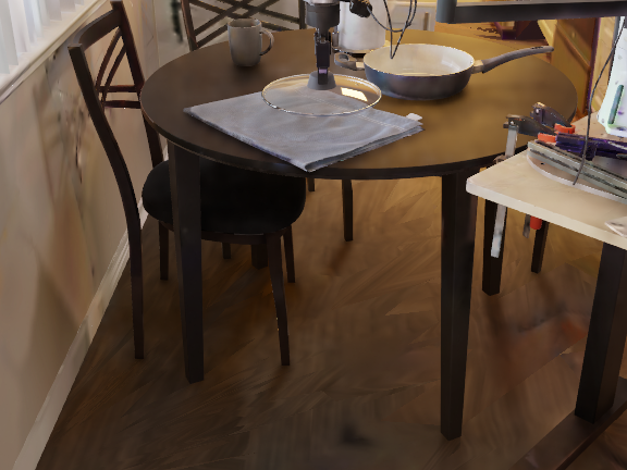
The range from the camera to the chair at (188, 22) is 3.03 metres.
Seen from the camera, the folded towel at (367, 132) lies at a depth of 1.94 metres.
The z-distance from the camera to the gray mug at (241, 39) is 2.33 metres.
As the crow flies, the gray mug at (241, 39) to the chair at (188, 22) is 0.76 metres.
